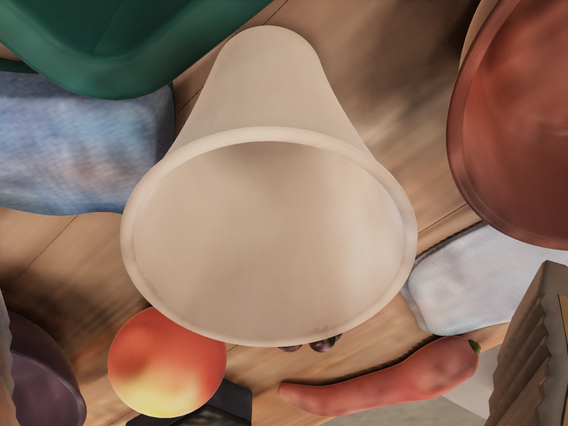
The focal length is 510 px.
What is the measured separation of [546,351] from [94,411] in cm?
44.6

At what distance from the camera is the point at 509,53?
22.0 cm

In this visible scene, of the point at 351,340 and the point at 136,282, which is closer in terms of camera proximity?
the point at 136,282

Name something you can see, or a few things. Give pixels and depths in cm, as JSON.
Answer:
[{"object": "orange red chili pepper", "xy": [420, 369], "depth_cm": 36.6}, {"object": "off-white cup", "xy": [326, 244], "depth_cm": 19.6}]

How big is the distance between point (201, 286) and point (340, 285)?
5.1 cm

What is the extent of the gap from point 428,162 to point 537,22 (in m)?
0.082

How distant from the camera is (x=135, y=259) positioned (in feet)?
0.503

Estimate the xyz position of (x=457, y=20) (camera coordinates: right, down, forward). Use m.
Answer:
(0.074, -0.082, 0.215)

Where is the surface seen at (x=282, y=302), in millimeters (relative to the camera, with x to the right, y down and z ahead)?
(0, 34, 191)

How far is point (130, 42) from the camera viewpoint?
0.145 metres

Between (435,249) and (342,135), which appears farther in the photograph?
(435,249)

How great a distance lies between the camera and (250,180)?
223 millimetres

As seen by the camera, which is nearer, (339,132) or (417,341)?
(339,132)

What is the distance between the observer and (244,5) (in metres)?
0.132

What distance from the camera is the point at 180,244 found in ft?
0.595

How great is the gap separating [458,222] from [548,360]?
8.32 inches

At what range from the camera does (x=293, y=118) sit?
13.2cm

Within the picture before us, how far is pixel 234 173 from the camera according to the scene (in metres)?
0.221
